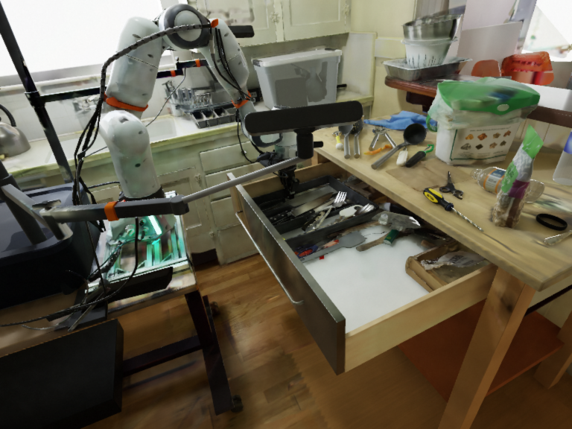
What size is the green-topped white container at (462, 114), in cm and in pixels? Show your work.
Real span ≈ 27.5 cm
Opposite edges: (482, 78), (484, 164)
Apparent span = √((484 − 482)² + (164 − 78)²) = 86 px
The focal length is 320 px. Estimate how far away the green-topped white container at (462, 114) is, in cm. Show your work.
Depth = focal length × real span ÷ apparent span = 320 × 27.5 ÷ 86 = 102.3 cm
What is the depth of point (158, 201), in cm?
53.0
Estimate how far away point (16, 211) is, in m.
0.754
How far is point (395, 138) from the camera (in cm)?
130.1
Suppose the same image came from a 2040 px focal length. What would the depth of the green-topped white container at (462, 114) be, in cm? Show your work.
Depth = focal length × real span ÷ apparent span = 2040 × 27.5 ÷ 86 = 652.3 cm
